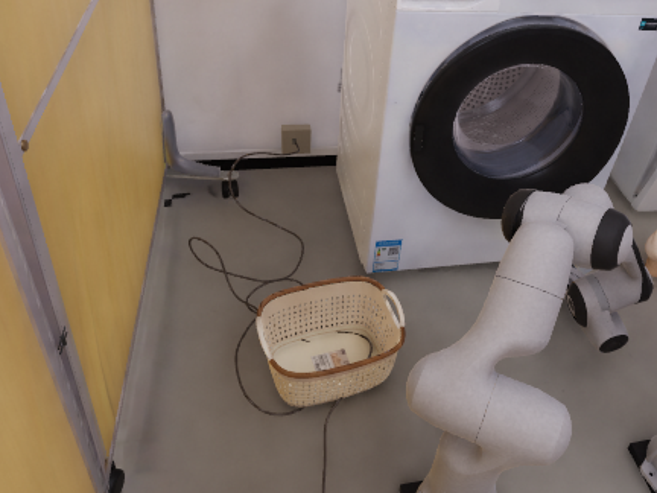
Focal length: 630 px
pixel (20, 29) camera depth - 0.7 metres
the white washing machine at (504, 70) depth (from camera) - 1.2 metres
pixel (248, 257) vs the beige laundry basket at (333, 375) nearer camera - the beige laundry basket at (333, 375)
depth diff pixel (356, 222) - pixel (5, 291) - 1.0 metres
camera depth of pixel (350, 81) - 1.6 metres
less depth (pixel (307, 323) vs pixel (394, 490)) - pixel (394, 490)
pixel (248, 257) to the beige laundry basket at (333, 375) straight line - 0.5 metres
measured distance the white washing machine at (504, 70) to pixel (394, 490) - 0.9 metres
